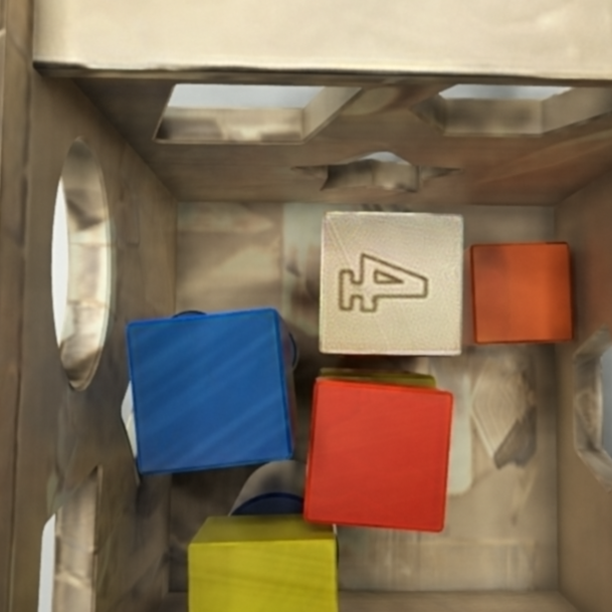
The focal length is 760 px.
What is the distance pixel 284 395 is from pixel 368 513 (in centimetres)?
3.2

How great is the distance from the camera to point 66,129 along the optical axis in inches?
5.26

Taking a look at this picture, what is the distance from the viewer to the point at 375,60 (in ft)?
0.386

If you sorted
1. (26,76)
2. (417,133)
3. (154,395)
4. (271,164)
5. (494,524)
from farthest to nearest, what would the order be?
(494,524), (271,164), (417,133), (154,395), (26,76)

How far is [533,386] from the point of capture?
0.780ft

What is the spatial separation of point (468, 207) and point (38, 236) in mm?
154

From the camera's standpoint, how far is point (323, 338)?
15.5cm

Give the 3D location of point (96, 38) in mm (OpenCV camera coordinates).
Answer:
(-32, -41, 118)

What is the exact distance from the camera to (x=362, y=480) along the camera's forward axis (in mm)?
153

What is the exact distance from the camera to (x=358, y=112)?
5.95 inches

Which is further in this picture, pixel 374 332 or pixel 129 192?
pixel 129 192

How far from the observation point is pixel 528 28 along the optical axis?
118mm

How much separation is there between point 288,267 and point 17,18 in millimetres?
137

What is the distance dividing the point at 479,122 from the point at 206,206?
0.104 meters

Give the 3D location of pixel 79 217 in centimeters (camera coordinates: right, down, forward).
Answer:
(-4.7, -1.8, 16.0)

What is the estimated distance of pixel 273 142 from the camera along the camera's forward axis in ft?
0.575
